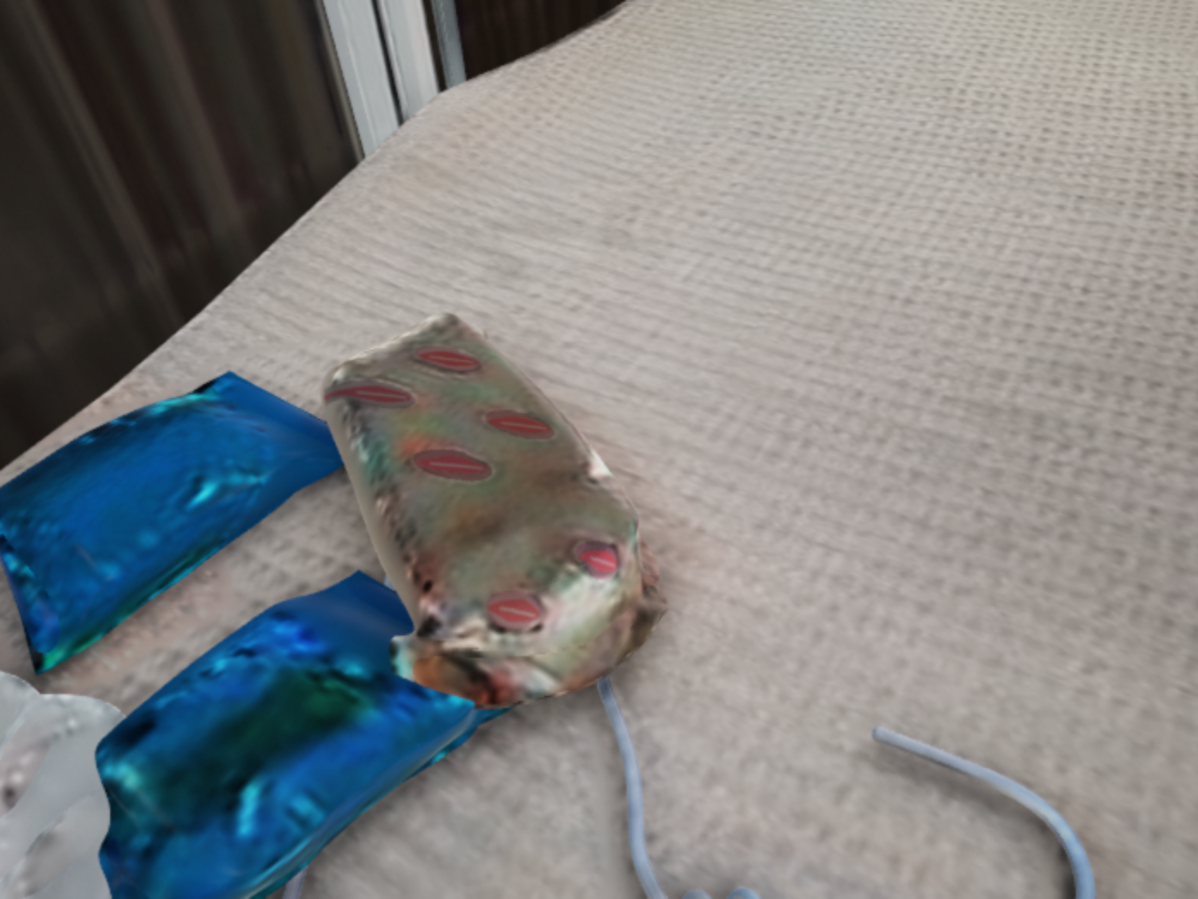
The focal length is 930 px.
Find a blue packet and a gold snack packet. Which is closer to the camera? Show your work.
Blue packet: at (102, 557), depth ≈ 29.5 cm
Gold snack packet: at (558, 546), depth ≈ 26.0 cm
Compare the depths: 26.0 < 29.5
Answer: gold snack packet
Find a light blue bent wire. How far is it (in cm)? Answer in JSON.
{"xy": [966, 765], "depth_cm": 23.3}
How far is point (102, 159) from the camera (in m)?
0.521
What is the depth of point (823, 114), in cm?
54.3
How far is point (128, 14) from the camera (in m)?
0.489
